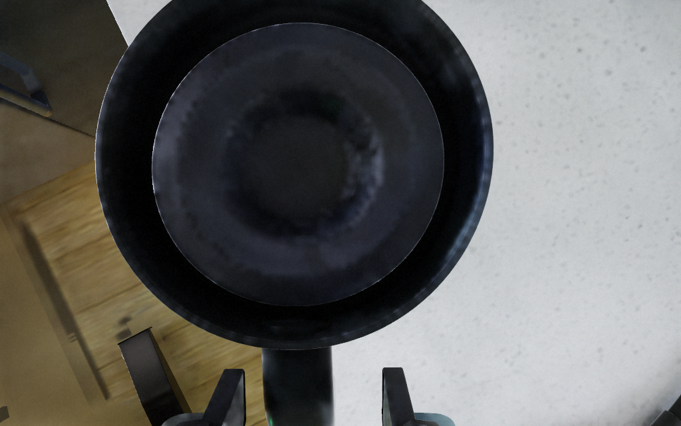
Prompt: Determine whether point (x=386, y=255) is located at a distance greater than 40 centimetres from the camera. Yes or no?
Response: no

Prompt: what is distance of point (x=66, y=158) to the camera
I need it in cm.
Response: about 107 centimetres

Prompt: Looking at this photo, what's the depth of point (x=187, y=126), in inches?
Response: about 7 inches

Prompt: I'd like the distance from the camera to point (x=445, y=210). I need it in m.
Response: about 0.20 metres

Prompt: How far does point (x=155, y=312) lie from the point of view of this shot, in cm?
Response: about 126 centimetres

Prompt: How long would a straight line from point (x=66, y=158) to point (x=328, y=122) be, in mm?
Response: about 1031 millimetres

